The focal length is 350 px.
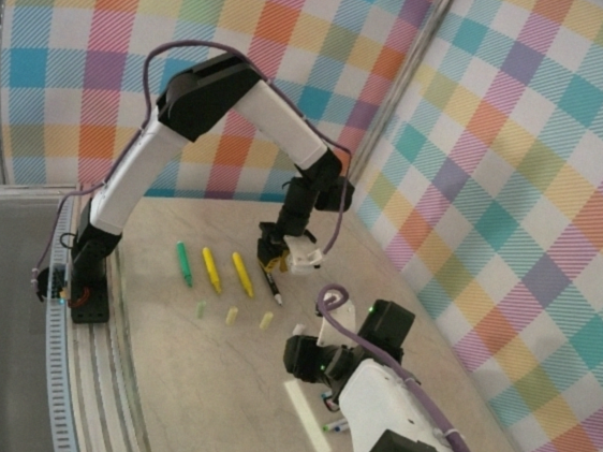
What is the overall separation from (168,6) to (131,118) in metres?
0.266

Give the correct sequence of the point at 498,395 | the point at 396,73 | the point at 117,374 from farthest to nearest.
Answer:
the point at 396,73, the point at 498,395, the point at 117,374

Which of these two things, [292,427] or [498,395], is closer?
[292,427]

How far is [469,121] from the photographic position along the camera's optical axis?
2.486 feet

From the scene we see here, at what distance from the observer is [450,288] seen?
81.1cm

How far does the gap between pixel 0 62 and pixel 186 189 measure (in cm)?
58.8

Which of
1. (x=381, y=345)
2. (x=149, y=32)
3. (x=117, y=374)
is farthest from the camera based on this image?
(x=149, y=32)

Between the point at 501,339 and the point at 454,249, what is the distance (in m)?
0.254

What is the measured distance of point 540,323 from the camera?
0.598m

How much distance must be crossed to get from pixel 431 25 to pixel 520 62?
11.25 inches

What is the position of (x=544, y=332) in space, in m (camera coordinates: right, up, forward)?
(0.518, -0.225, 0.587)

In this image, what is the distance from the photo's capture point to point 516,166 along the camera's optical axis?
657 millimetres

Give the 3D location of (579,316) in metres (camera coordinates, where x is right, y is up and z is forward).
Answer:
(0.560, -0.179, 0.521)

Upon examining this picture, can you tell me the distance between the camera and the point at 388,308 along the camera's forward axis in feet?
1.255

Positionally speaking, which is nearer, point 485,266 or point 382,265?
point 485,266

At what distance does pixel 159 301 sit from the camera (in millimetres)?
599

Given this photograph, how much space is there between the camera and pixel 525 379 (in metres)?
0.611

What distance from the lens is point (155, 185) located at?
855mm

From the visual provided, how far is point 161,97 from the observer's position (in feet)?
1.400

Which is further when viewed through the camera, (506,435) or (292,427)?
(506,435)

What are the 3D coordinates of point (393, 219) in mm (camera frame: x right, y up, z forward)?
(267, 20, 984)

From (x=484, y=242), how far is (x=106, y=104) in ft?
3.009

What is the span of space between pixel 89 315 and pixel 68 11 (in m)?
0.577
